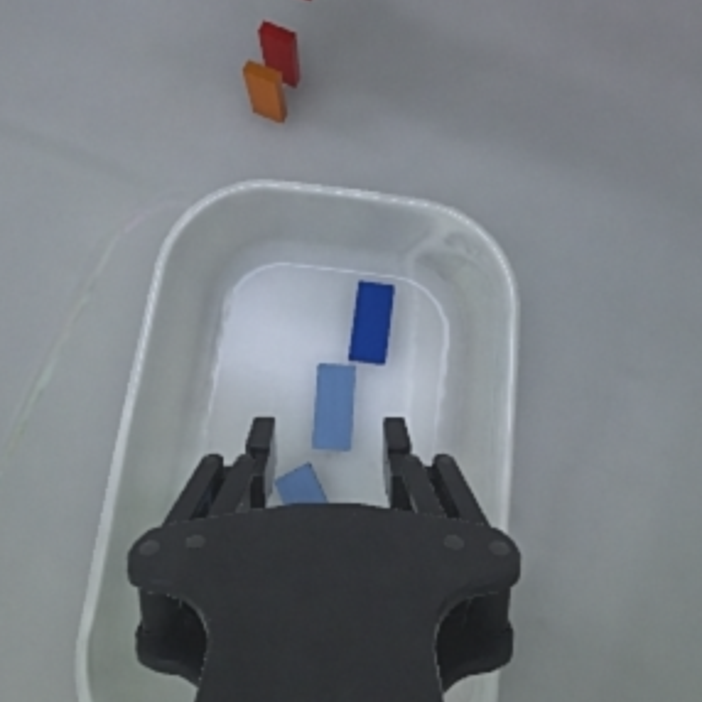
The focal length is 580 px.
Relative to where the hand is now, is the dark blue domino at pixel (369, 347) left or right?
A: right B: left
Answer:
A
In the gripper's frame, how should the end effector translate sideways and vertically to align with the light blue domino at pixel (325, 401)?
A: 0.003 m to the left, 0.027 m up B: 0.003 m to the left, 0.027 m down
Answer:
B
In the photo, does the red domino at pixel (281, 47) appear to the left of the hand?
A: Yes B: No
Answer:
A
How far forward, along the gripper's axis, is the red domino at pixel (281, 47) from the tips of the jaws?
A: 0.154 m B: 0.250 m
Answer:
A
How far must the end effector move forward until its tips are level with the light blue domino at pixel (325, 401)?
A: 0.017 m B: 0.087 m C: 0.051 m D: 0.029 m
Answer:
B
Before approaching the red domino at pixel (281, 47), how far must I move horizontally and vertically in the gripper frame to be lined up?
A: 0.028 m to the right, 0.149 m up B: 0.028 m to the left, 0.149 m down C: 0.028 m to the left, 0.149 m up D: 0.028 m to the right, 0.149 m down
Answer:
C
